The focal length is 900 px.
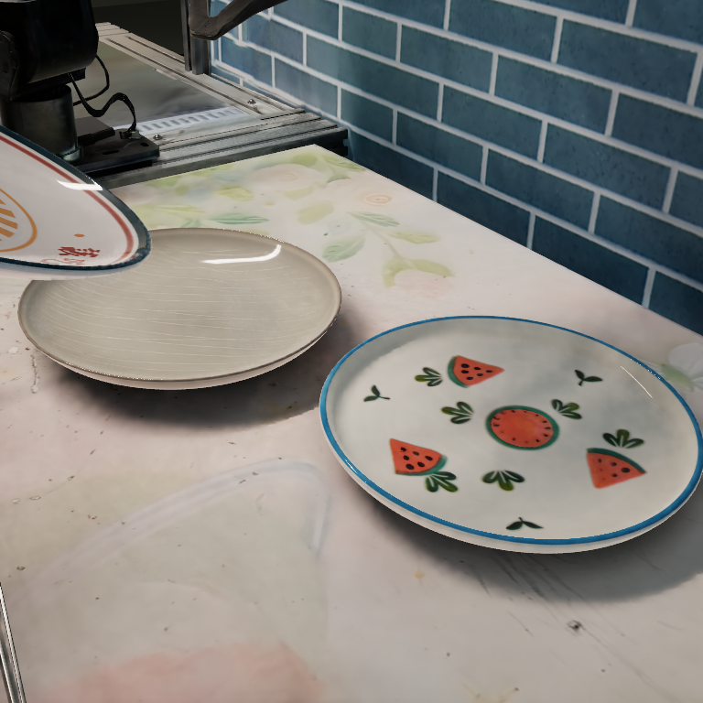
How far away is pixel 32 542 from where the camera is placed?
42.6 centimetres

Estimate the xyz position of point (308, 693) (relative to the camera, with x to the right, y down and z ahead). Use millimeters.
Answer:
(-18, 138, 361)

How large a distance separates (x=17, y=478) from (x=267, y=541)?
0.138m

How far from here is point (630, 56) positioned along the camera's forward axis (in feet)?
2.152

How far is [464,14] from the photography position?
30.37 inches

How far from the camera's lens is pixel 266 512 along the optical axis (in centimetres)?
45.0

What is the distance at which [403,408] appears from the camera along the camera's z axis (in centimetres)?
51.5

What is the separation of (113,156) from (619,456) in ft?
1.802

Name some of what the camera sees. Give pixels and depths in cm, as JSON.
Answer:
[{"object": "plain beige plate", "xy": [169, 319], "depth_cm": 59.2}, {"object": "white plate", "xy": [559, 476], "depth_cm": 46.9}]

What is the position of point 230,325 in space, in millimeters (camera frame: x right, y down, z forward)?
(-80, -17, 588)

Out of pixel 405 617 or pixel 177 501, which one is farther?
pixel 177 501

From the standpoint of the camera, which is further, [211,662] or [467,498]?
[467,498]

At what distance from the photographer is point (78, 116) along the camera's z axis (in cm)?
95.8

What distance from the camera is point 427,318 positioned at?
0.623 meters

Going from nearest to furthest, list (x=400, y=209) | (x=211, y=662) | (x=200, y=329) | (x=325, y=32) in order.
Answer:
(x=211, y=662), (x=200, y=329), (x=400, y=209), (x=325, y=32)

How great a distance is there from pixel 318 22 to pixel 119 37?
0.461 m

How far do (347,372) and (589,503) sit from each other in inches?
6.27

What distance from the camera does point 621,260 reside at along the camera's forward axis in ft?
2.374
